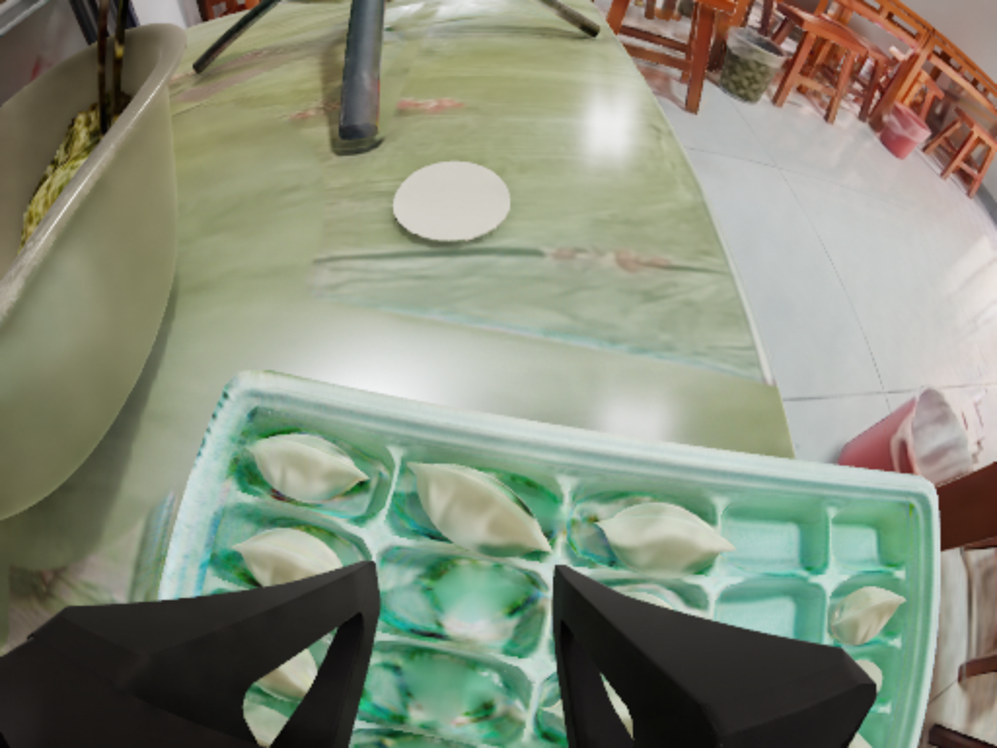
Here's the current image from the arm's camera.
[request] What would a ruler say the dumpling at column 468, row 499 is, lengthwise? I need it in meters. Format: JSON
[reply] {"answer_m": 0.051}
[request] Estimate how far from the lens the white dough wrapper at column 452, row 211 is. I need it in meters. Format: JSON
[reply] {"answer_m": 0.227}
[request] Nearer to camera: the phone tripod stand at column 369, row 43, or the chair at column 694, row 65? Format: JSON
[reply] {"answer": "phone tripod stand"}
